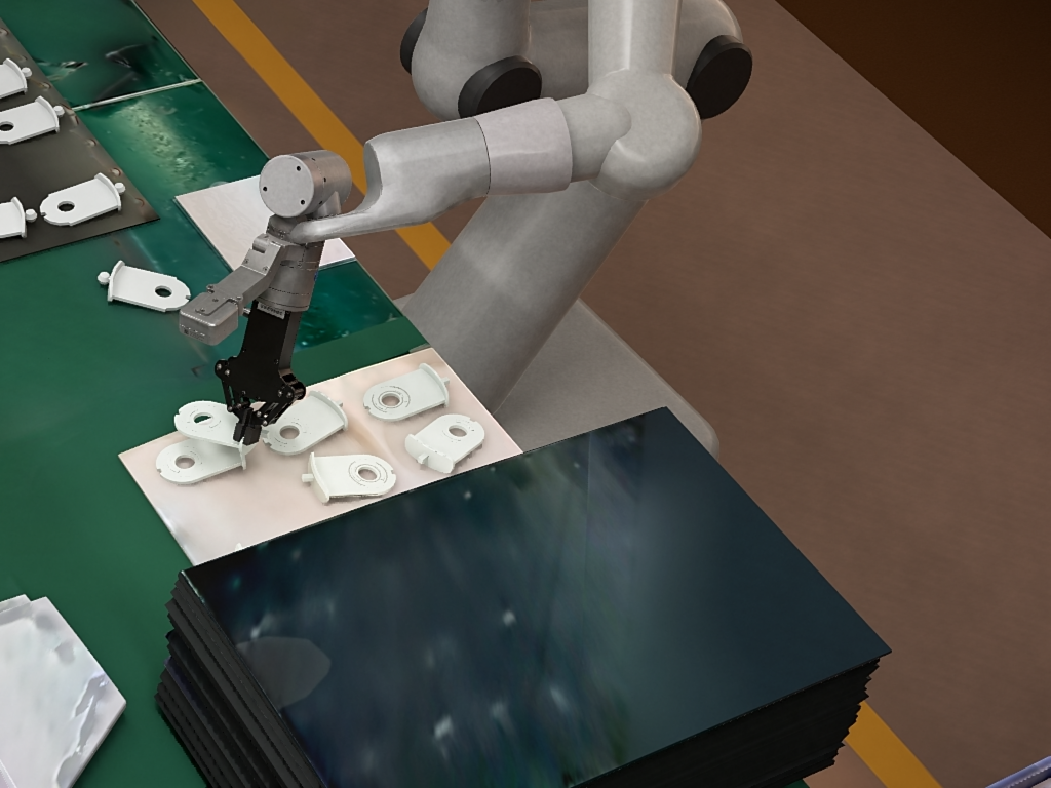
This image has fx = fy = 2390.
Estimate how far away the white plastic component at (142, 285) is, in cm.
254.3
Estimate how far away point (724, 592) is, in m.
2.132
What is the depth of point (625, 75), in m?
2.328
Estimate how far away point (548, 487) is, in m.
2.202
